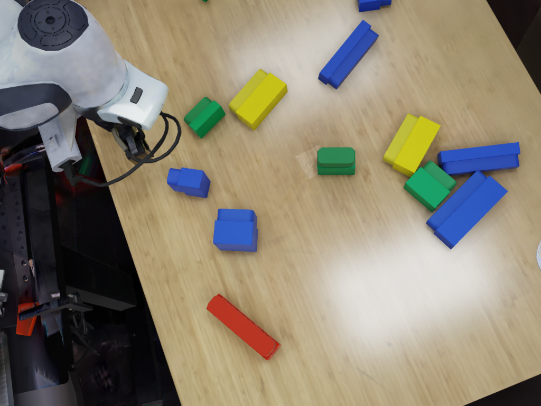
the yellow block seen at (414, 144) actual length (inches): 3.9
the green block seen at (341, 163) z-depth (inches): 39.4
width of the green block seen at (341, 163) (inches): 2.4
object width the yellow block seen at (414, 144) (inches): 2.3
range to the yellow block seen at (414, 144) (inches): 40.3
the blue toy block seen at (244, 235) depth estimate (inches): 38.6
